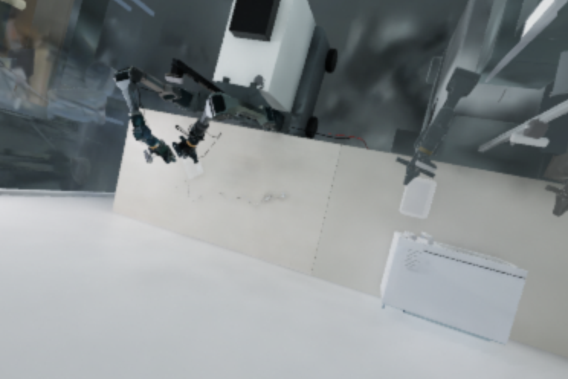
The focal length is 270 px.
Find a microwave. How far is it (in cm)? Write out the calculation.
Pixel: (446, 289)
Edge pixels: (439, 323), (462, 249)
Apparent span = sqrt((462 - 439)^2 + (323 - 249)^2) = 77 px
Actual span ≈ 30.5 cm
Distance from the camera = focal length * actual span / apparent span = 270 * 30.5 / 77 = 106.9 cm
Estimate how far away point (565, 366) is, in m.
1.05
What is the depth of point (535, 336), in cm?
116.4
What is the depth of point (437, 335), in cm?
106.2
